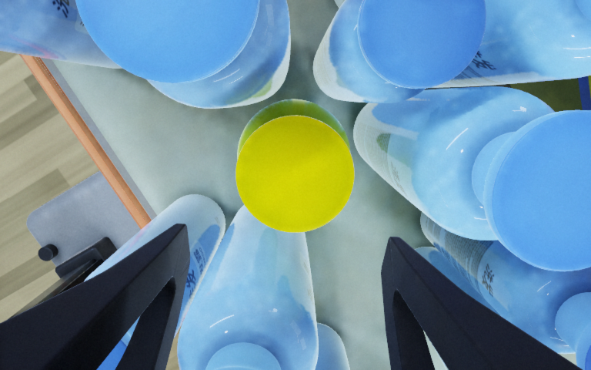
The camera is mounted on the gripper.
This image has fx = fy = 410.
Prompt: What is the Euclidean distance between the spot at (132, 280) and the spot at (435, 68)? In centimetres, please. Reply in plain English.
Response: The Euclidean distance from the spot at (132, 280) to the spot at (435, 68) measures 10.7cm.

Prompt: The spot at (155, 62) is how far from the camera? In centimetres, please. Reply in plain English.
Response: The camera sees the spot at (155, 62) at a depth of 10.2cm.

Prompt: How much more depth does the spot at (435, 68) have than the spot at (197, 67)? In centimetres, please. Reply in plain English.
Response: Measured from the camera, the spot at (435, 68) sits behind the spot at (197, 67) by 2.7cm.

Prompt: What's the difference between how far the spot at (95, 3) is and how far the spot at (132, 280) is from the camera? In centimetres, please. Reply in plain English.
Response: The spot at (95, 3) is more remote from the camera than the spot at (132, 280) by 2.2cm.

